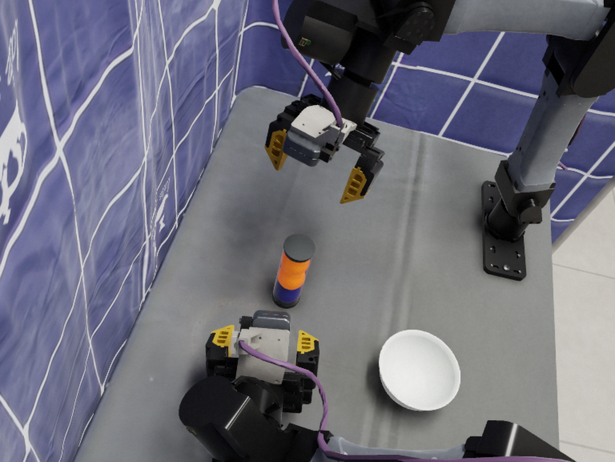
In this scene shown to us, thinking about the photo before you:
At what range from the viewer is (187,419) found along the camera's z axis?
53.9 cm

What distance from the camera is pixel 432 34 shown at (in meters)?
0.608

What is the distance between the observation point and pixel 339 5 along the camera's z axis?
58.8 cm

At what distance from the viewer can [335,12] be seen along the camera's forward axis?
588mm

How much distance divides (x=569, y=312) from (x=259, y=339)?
1519mm

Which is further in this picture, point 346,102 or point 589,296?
point 589,296

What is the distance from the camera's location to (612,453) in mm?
1597

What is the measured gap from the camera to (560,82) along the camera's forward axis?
0.708 metres

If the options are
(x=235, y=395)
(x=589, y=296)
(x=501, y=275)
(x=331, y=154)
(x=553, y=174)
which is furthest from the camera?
(x=589, y=296)

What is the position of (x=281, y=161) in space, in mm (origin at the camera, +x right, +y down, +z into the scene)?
(-32, -86, 724)

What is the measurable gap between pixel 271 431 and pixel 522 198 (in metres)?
0.544

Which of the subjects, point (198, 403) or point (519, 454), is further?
point (198, 403)

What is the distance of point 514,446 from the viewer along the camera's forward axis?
382 mm

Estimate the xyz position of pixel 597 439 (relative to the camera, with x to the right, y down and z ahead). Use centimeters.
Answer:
(80.6, 57.9, 161.3)

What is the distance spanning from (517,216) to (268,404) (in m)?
0.526

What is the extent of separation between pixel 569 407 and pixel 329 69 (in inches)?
55.74

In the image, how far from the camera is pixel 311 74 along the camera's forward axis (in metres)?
0.566
